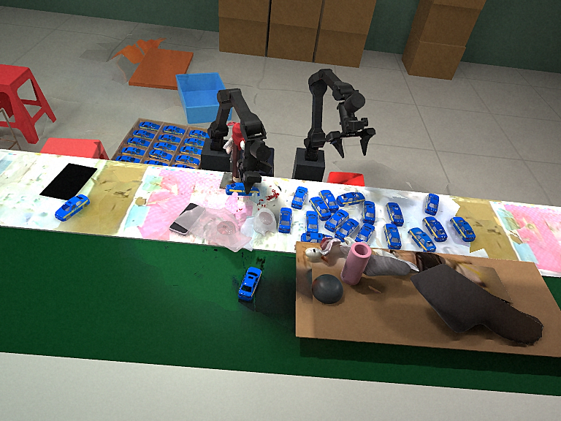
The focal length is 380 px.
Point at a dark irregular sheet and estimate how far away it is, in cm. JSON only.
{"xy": [473, 305], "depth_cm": 118.0}
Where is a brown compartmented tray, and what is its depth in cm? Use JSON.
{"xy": [180, 145], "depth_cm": 215.7}
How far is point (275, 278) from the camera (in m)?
1.361
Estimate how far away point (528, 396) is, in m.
1.146
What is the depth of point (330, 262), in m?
1.365
